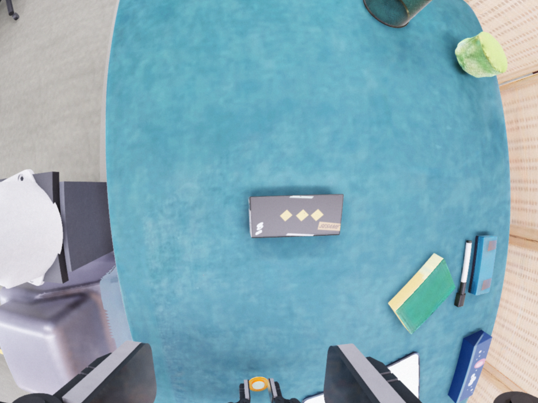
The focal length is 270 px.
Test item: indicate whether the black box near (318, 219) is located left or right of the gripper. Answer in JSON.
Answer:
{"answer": "right"}
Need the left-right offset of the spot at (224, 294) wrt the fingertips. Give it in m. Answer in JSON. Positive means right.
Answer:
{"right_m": -0.034}
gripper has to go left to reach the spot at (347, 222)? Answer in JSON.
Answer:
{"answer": false}
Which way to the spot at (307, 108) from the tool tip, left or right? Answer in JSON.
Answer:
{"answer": "right"}
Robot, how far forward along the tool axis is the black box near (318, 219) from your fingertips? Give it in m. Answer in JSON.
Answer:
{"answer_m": 0.241}
